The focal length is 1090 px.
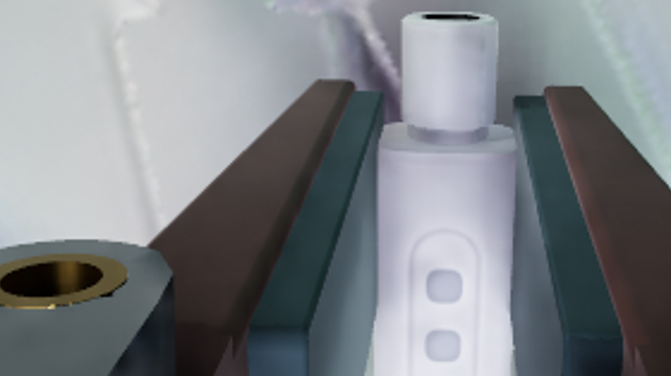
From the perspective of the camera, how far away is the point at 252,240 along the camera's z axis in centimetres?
6.5

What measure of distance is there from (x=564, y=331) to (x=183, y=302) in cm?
1.9

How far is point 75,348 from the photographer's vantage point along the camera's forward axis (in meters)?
0.039

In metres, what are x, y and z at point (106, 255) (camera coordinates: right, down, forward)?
(-0.010, 0.003, 0.049)

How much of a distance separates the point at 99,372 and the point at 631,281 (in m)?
0.032

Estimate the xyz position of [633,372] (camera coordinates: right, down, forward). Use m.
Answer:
(0.014, 0.009, 0.050)

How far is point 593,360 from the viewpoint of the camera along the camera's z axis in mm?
53

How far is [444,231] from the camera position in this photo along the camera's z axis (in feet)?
0.333

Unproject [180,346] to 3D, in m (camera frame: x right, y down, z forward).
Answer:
(-0.007, 0.007, 0.050)

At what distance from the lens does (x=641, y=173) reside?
0.078m

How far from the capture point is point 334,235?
2.70 inches

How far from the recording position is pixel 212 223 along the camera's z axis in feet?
0.224

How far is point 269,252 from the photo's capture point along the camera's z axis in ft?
0.209

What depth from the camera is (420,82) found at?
0.100 m
